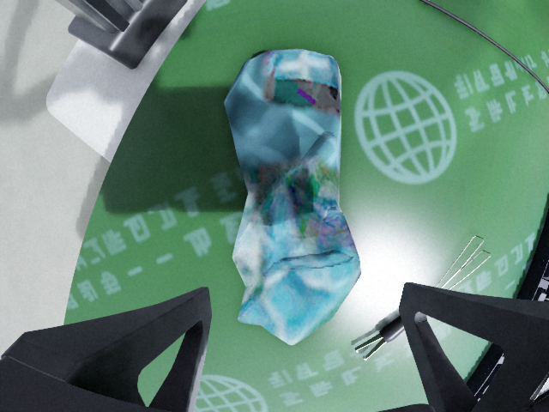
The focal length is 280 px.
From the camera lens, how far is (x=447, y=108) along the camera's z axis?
0.168 metres

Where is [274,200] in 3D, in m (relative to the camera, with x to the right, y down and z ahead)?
(0.000, -0.003, 0.166)

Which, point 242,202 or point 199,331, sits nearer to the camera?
point 199,331

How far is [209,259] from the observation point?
0.182 metres

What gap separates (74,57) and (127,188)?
42.9 centimetres

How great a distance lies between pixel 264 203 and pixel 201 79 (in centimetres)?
9.3

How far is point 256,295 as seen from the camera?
0.177 m

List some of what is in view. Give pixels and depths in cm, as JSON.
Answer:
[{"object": "keycap puller", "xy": [395, 329], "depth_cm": 17.9}, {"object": "keyboard cable", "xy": [460, 20], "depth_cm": 15.4}, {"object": "blue cloth", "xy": [268, 94], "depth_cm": 16.1}]

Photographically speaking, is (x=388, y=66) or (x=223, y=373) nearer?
(x=388, y=66)

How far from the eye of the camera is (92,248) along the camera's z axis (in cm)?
18.1

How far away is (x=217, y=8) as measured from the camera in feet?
0.520

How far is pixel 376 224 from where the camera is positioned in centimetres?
18.0

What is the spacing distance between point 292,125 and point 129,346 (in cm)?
14.6

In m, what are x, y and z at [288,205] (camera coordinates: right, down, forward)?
(0.009, 0.000, 0.168)

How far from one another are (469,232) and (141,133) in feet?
0.836

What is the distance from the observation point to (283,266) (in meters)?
0.169

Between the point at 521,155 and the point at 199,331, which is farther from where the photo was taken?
the point at 521,155

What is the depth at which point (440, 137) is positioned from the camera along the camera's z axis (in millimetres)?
171
